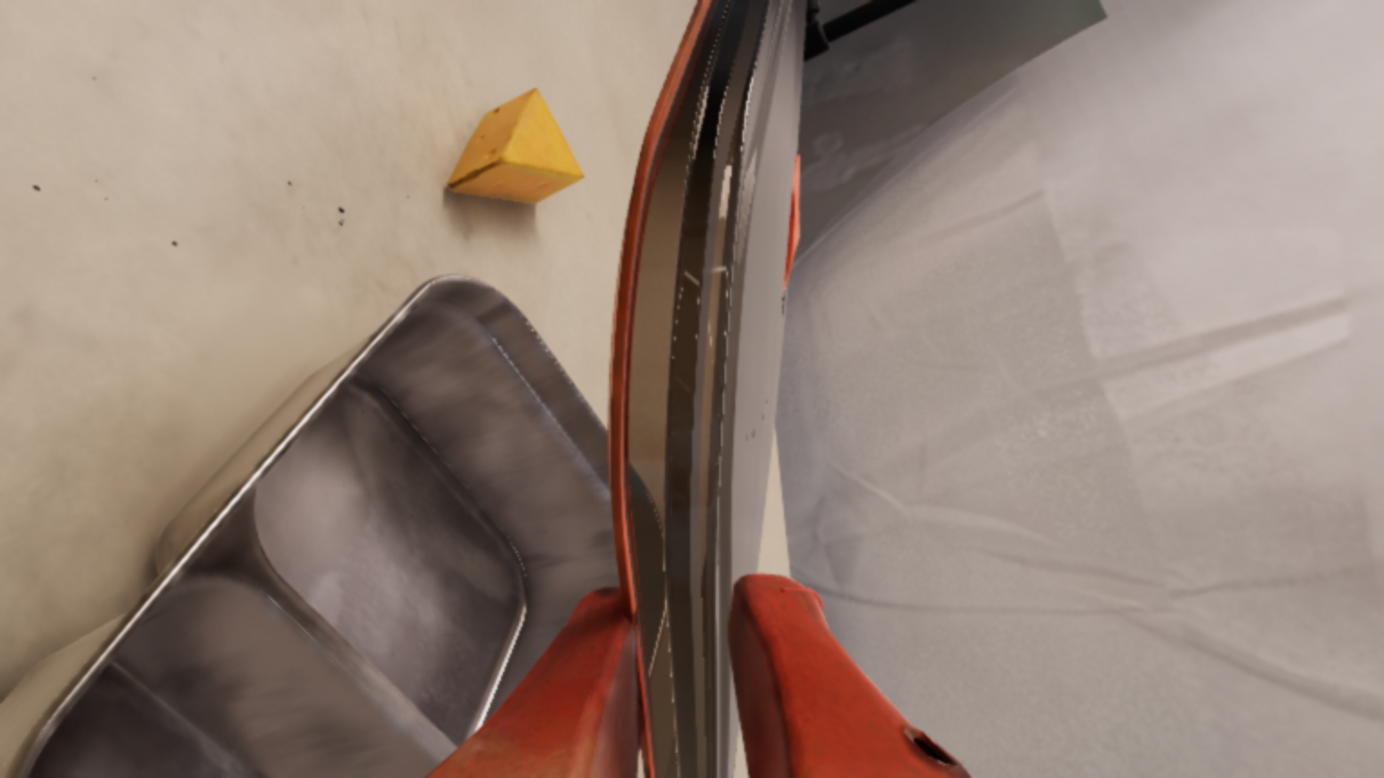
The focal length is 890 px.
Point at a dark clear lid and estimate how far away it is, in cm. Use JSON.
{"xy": [674, 526], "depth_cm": 8.8}
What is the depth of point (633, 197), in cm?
9.3
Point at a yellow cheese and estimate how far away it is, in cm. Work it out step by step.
Pixel: (523, 171)
Edges: (483, 116), (527, 203)
Span in pixels = sqrt((527 - 483)^2 + (203 - 116)^2) = 97 px
Actual span: about 4.7 cm
Depth = focal length * actual span / span in pixels = 890 * 4.7 / 97 = 43.1 cm
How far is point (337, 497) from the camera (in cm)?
29.1
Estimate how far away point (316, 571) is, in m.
0.275
